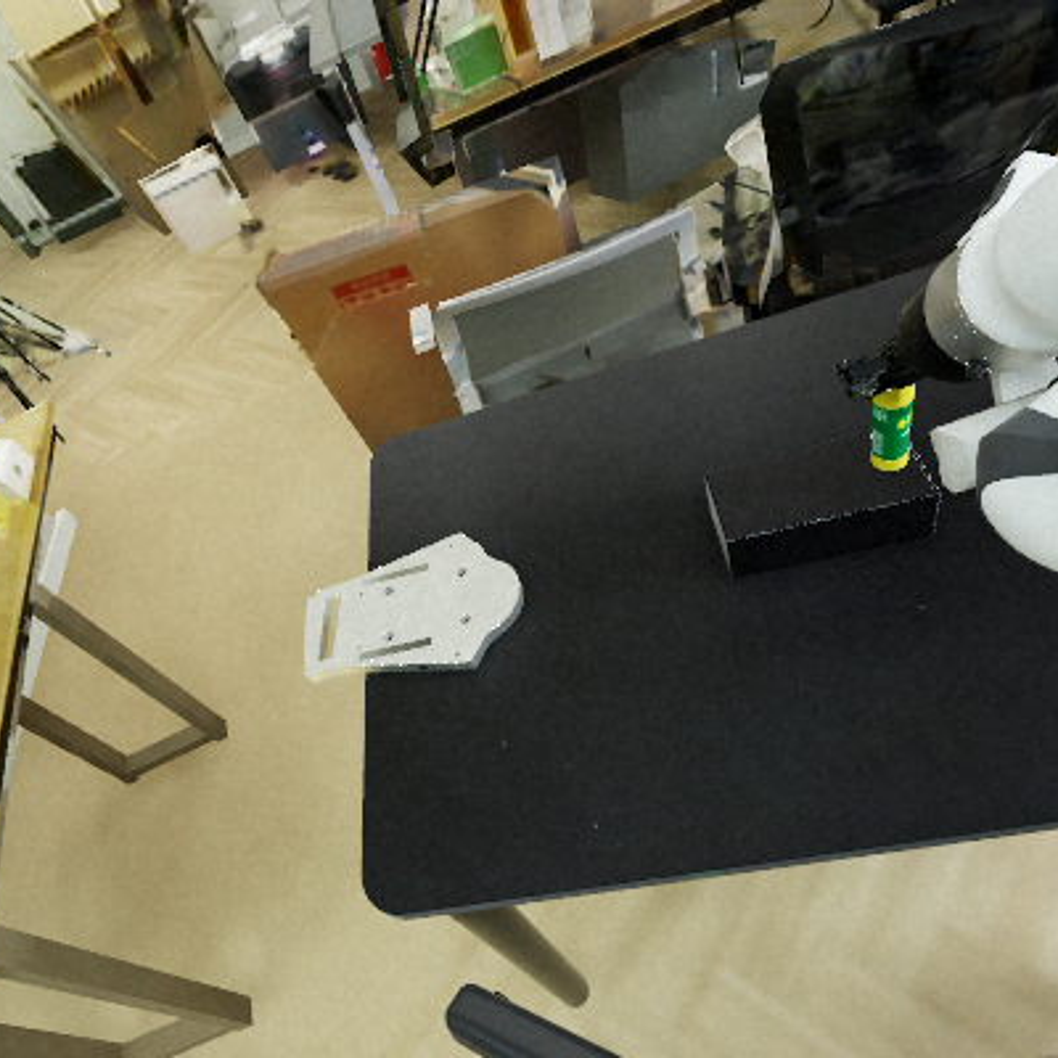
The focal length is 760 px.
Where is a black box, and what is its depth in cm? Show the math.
Location: (744, 498)
Opposite edges: (812, 444), (836, 557)
Size in the image = √((836 − 812)² + (557 − 444)²) = 116 px
True size ≈ 12.3 cm
Distance from the camera = focal length × true size ÷ size in the image = 760 × 12.3 ÷ 116 = 80.6 cm
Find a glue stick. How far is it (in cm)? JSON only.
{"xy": [895, 453], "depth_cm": 69.6}
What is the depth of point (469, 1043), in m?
0.485
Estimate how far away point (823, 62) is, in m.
1.017
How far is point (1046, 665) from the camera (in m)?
0.680
